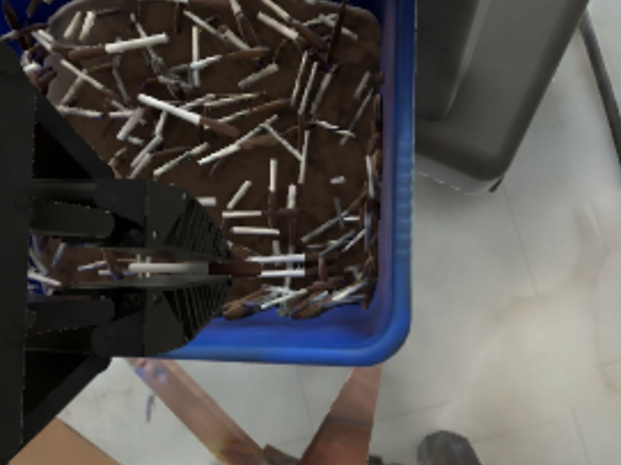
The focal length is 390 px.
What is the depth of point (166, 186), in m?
0.130
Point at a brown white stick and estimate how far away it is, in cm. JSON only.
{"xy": [90, 51], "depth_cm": 24.7}
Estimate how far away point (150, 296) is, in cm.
12.2
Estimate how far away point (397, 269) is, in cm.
21.5
